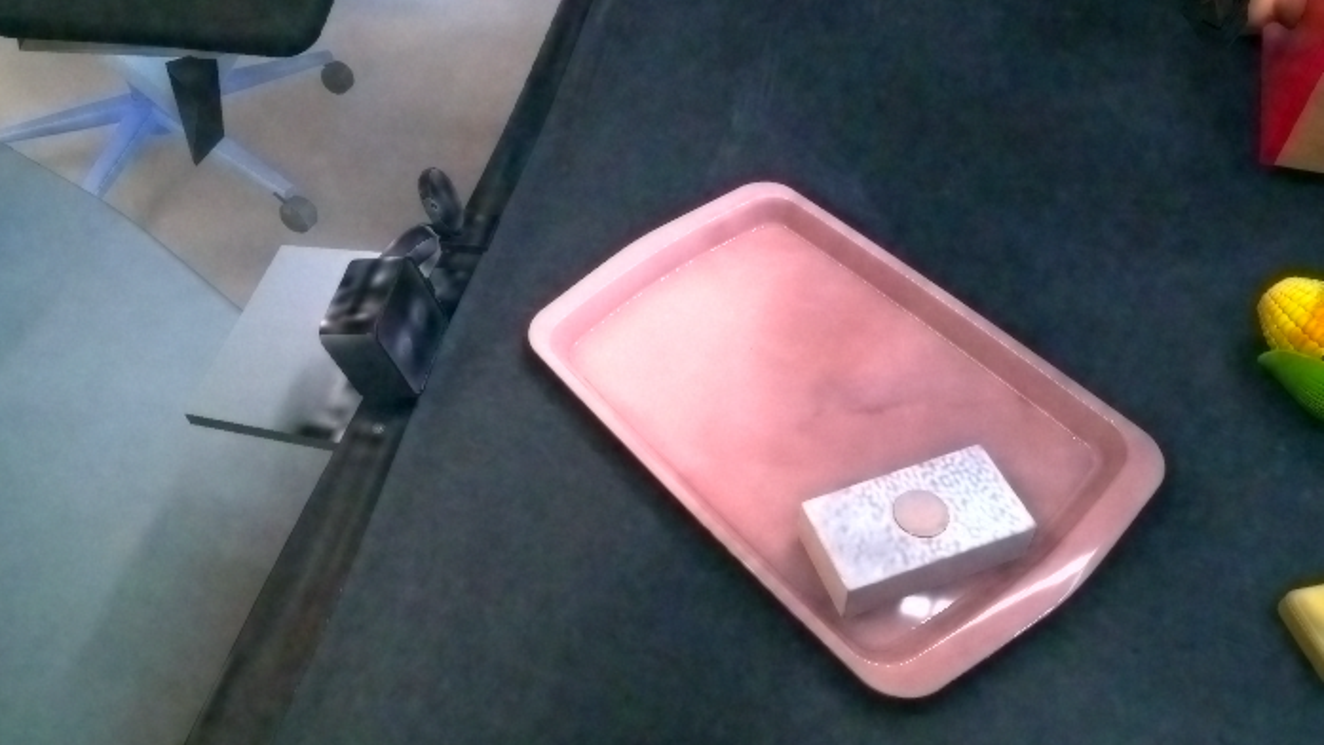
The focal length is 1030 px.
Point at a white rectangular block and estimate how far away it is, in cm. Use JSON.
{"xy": [842, 534], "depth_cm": 35.3}
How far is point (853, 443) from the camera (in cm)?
40.3
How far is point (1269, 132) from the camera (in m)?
0.47
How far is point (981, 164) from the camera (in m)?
0.51
